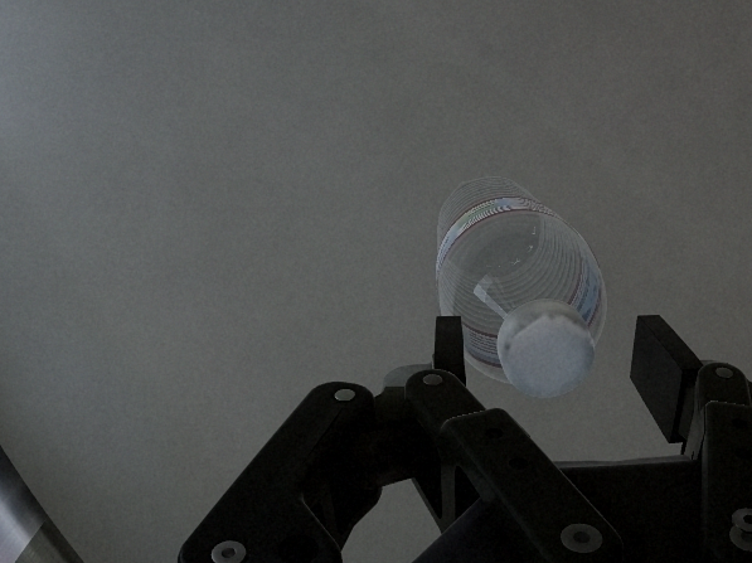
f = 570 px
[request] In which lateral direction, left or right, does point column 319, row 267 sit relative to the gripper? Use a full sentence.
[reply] Relative to my fingers, point column 319, row 267 is on my left.
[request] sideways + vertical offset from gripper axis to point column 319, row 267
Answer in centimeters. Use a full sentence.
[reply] The alignment correction needed for point column 319, row 267 in the tool frame is 10.9 cm to the left and 3.3 cm down.
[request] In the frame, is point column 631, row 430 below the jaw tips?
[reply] Yes.
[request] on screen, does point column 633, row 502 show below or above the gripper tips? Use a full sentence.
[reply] Point column 633, row 502 appears below the gripper tips in the image.
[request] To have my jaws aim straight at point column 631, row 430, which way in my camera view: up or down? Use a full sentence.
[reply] Judging by the wrist camera, the tool tip reaches alignment with point column 631, row 430 by moving down.
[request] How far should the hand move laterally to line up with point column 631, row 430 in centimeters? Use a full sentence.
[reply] The side offset from the fingertips to point column 631, row 430 works out to 10.5 cm to the right.
